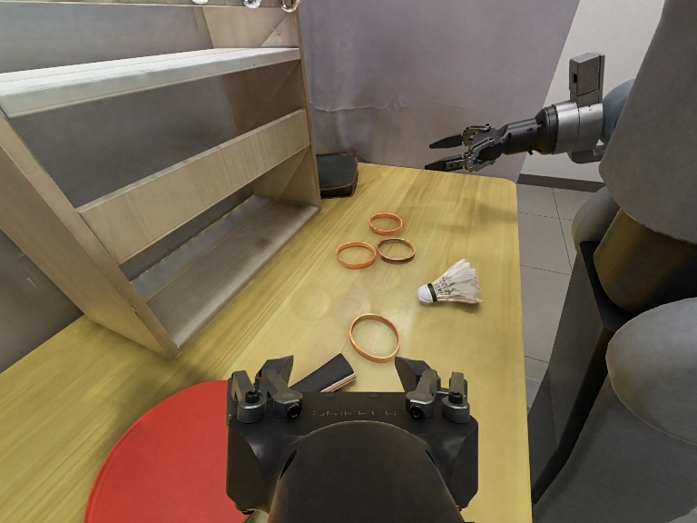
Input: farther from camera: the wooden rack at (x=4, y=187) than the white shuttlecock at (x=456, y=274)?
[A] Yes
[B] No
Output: [B] No
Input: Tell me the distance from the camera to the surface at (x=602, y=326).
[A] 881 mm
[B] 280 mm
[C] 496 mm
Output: [B] 280 mm
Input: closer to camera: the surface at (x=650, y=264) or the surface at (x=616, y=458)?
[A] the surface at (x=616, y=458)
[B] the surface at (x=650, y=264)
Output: [B] the surface at (x=650, y=264)
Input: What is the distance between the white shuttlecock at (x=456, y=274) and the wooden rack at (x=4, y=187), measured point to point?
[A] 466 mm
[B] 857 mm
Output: [A] 466 mm
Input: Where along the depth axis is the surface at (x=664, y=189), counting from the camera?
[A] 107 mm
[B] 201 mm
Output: [B] 201 mm
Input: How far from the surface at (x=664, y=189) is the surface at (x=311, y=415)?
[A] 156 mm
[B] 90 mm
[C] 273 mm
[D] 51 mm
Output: [C] 273 mm
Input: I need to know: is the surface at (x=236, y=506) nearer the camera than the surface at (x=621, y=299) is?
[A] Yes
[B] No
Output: [A] Yes
